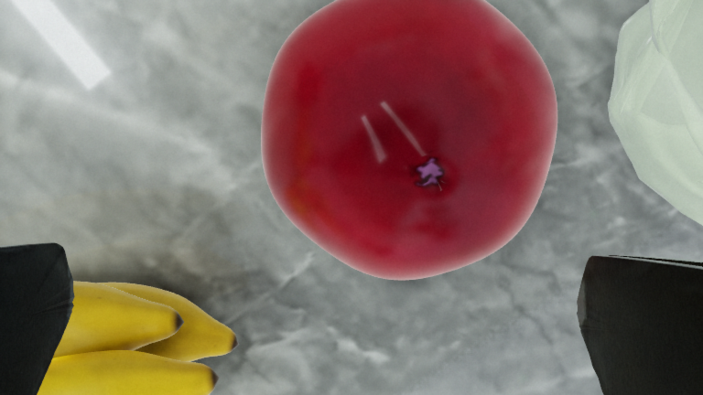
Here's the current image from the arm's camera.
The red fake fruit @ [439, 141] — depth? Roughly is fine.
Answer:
approx. 13 centimetres
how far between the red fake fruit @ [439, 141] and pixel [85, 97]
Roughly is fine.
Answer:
approx. 11 centimetres
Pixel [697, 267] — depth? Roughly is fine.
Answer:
approx. 8 centimetres
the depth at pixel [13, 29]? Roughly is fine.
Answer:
approx. 19 centimetres
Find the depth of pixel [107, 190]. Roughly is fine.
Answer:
approx. 20 centimetres
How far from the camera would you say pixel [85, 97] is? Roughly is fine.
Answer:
approx. 19 centimetres
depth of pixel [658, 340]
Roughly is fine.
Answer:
approx. 8 centimetres
